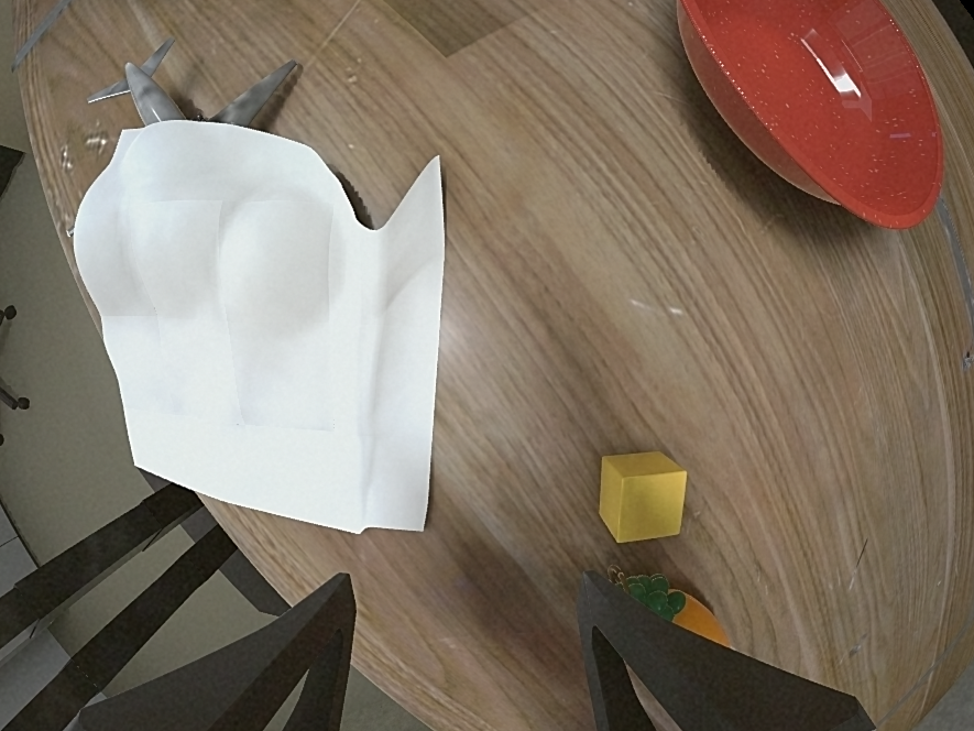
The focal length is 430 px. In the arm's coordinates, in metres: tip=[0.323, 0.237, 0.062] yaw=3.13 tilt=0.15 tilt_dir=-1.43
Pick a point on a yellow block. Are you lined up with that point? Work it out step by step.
Yellow block: pixel (638, 497)
Spot straight below the gripper: (468, 489)
Offset right in the picture: about 0.062 m
Offset up in the picture: about 0.006 m
Picture right, in the arm's axes = (cos(yaw), sin(yaw)) = (cos(3.13), sin(3.13)) = (-1.000, 0.012)
Picture up, in the arm's axes = (-sin(yaw), cos(yaw)) = (-0.012, -1.000)
Move = offset right * picture right + offset up * picture up = 0.062 * (-1.000, 0.012) + 0.006 * (-0.012, -1.000) = (-0.062, -0.005) m
Target = tip + move = (0.323, 0.237) + (-0.062, -0.005) = (0.261, 0.232) m
Length of the move = sqrt((-0.062)^2 + (-0.005)^2) = 0.062 m
Lined up (within 0.02 m)? 0.062 >= 0.02, so no
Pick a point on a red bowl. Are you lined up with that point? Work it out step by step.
Red bowl: pixel (801, 99)
Spot straight below the gripper: (468, 489)
Offset right in the picture: about 0.171 m
Offset up in the picture: about 0.189 m
Picture right, in the arm's axes = (cos(yaw), sin(yaw)) = (cos(3.13), sin(3.13)) = (-1.000, 0.012)
Picture up, in the arm's axes = (-sin(yaw), cos(yaw)) = (-0.012, -1.000)
Move = offset right * picture right + offset up * picture up = 0.171 * (-1.000, 0.012) + 0.189 * (-0.012, -1.000) = (-0.173, -0.187) m
Target = tip + move = (0.323, 0.237) + (-0.173, -0.187) = (0.150, 0.050) m
Length of the move = sqrt((-0.173)^2 + (-0.187)^2) = 0.255 m
Lined up (within 0.02 m)? 0.255 >= 0.02, so no
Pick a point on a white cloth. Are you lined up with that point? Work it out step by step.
White cloth: pixel (258, 249)
Spot straight below the gripper: (468, 489)
Offset right in the picture: about -0.070 m
Offset up in the picture: about 0.094 m
Picture right, in the arm's axes = (cos(yaw), sin(yaw)) = (cos(3.13), sin(3.13)) = (-1.000, 0.012)
Picture up, in the arm's axes = (-sin(yaw), cos(yaw)) = (-0.012, -1.000)
Move = offset right * picture right + offset up * picture up = -0.070 * (-1.000, 0.012) + 0.094 * (-0.012, -1.000) = (0.069, -0.095) m
Target = tip + move = (0.323, 0.237) + (0.069, -0.095) = (0.392, 0.142) m
Length of the move = sqrt(0.069^2 + (-0.095)^2) = 0.117 m
Lined up (within 0.02 m)? 0.117 >= 0.02, so no
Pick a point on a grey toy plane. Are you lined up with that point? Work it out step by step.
Grey toy plane: pixel (134, 83)
Spot straight below the gripper: (468, 489)
Offset right in the picture: about -0.139 m
Offset up in the picture: about 0.178 m
Picture right, in the arm's axes = (cos(yaw), sin(yaw)) = (cos(3.13), sin(3.13)) = (-1.000, 0.012)
Picture up, in the arm's axes = (-sin(yaw), cos(yaw)) = (-0.012, -1.000)
Move = offset right * picture right + offset up * picture up = -0.139 * (-1.000, 0.012) + 0.178 * (-0.012, -1.000) = (0.137, -0.180) m
Target = tip + move = (0.323, 0.237) + (0.137, -0.180) = (0.460, 0.057) m
Length of the move = sqrt(0.137^2 + (-0.180)^2) = 0.226 m
Lined up (within 0.02 m)? 0.226 >= 0.02, so no
